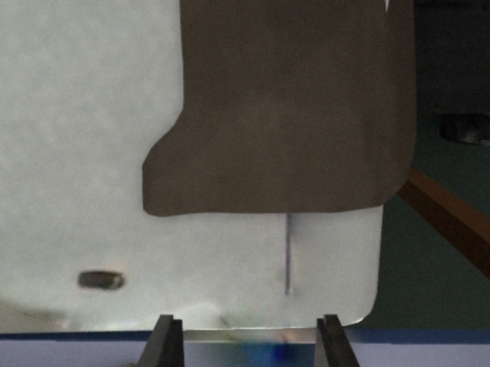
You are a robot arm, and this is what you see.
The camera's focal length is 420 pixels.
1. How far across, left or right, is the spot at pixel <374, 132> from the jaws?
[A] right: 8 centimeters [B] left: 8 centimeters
[A] right: 8 centimeters
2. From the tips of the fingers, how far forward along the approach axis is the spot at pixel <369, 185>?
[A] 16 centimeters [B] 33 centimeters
[A] 16 centimeters
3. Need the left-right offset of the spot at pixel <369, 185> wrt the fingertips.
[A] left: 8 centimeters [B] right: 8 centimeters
[B] right: 8 centimeters
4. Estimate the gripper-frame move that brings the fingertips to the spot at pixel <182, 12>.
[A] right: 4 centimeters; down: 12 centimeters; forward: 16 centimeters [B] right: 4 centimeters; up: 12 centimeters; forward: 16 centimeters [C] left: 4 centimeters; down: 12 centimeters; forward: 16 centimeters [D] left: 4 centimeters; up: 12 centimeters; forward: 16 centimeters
[D] left: 4 centimeters; up: 12 centimeters; forward: 16 centimeters
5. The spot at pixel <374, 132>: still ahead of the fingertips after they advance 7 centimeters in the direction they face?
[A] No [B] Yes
[B] Yes
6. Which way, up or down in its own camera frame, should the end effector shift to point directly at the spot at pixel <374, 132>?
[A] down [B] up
[B] up
